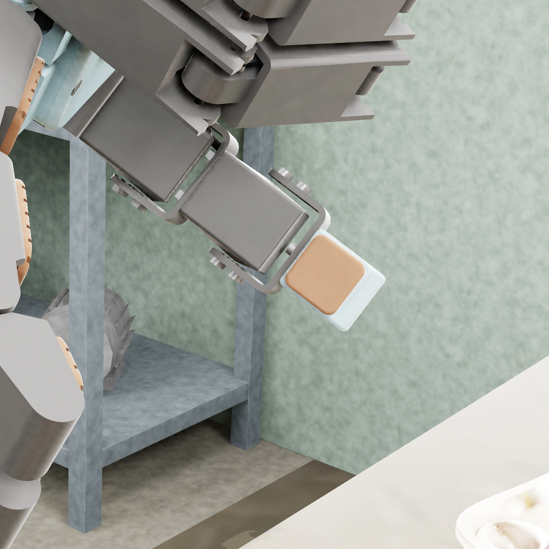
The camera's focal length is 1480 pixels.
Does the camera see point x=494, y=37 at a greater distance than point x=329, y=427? No.
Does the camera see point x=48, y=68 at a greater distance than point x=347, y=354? No.
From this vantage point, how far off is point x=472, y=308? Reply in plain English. The depth at point x=472, y=308 is 2.13 m.
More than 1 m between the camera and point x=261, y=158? Yes.
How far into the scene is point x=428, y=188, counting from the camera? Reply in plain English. The depth of point x=428, y=188 is 2.13 m.
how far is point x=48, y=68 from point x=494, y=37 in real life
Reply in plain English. The real-world distance between point x=494, y=37 and point x=48, y=68 is approximately 1.69 m.
